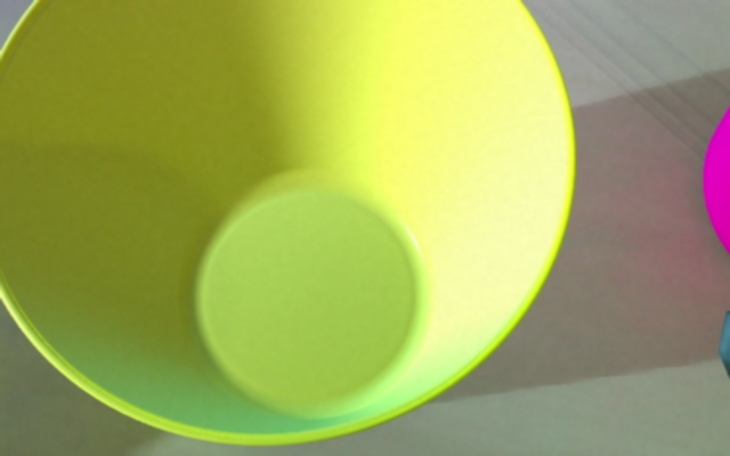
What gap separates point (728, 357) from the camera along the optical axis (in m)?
0.08

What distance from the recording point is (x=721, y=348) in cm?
8.1
